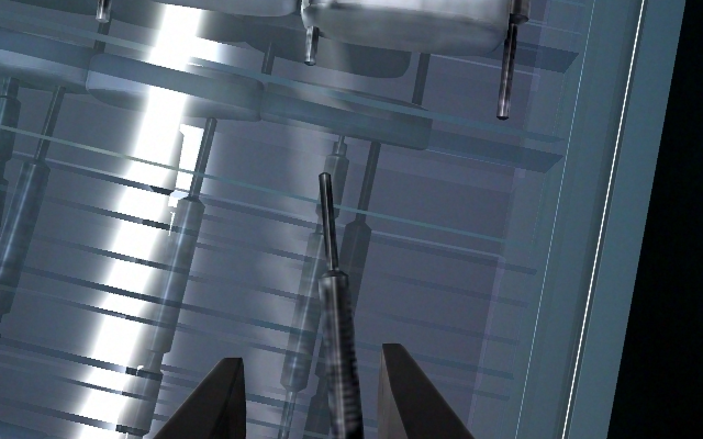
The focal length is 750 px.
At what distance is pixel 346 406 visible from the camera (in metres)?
0.129

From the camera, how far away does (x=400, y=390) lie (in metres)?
0.092

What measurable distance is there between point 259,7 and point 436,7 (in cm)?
3.4

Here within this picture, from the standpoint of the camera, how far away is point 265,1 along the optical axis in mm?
137

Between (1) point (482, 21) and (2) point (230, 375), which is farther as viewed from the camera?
(1) point (482, 21)

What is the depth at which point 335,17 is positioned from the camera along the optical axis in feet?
0.435

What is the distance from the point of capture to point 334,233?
135 mm

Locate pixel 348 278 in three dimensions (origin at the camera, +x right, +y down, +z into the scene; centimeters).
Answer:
(0.0, 1.0, 13.3)

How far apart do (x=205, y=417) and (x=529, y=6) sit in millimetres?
95

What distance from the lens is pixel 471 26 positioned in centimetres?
13.0

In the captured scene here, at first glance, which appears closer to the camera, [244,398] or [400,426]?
[400,426]

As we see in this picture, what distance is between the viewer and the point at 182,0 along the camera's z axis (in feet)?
0.465

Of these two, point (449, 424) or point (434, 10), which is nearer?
point (449, 424)

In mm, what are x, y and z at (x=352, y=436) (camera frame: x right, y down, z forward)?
(0, 37, 128)

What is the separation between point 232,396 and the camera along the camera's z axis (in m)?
0.099

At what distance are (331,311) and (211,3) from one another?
6.2 centimetres
